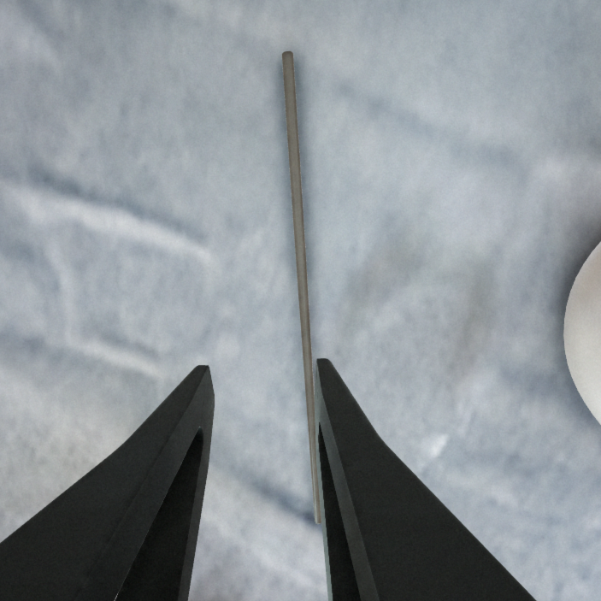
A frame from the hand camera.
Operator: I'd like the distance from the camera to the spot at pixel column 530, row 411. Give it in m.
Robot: Maybe 0.211m.
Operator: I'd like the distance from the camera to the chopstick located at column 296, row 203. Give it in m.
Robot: Maybe 0.195m.
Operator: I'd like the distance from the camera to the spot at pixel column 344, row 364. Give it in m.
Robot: Maybe 0.209m.
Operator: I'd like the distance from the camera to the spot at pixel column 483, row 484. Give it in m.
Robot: Maybe 0.215m.
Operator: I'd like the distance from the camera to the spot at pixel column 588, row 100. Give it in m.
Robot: Maybe 0.195m.
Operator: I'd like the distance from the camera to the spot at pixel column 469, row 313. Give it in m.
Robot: Maybe 0.206m.
